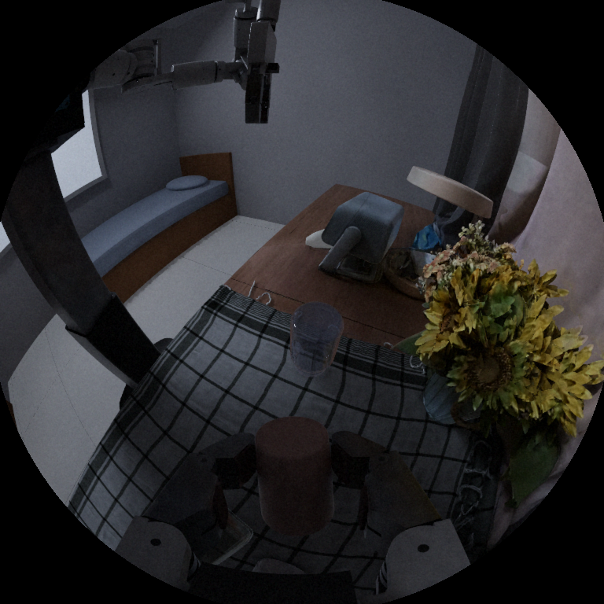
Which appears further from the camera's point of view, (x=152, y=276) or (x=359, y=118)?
(x=152, y=276)

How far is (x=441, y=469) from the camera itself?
222mm

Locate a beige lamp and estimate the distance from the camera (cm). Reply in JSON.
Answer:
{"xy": [476, 200], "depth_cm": 25.6}

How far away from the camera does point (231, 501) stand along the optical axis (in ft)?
0.649

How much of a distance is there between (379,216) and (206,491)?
0.474 meters

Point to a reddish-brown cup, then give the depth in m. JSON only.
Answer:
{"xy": [296, 446], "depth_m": 0.130}

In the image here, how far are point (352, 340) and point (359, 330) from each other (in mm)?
35

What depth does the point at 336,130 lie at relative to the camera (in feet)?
4.427

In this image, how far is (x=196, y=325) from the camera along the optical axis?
15.77 inches

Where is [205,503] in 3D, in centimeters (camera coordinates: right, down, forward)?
(-5.0, 10.5, 6.8)

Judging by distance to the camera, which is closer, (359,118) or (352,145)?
(359,118)

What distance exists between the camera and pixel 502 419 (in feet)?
0.326

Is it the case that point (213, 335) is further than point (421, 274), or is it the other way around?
point (421, 274)

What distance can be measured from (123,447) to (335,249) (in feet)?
1.926

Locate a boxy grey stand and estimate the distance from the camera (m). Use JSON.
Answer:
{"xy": [362, 222], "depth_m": 0.408}

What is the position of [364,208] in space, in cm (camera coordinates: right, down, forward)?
(13.2, -19.9, 41.3)

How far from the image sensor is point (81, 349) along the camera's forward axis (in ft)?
3.365

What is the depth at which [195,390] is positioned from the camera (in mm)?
313

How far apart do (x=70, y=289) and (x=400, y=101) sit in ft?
6.585

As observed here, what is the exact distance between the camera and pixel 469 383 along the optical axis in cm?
13.2

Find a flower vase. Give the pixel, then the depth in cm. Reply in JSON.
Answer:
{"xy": [481, 299], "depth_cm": 14.3}
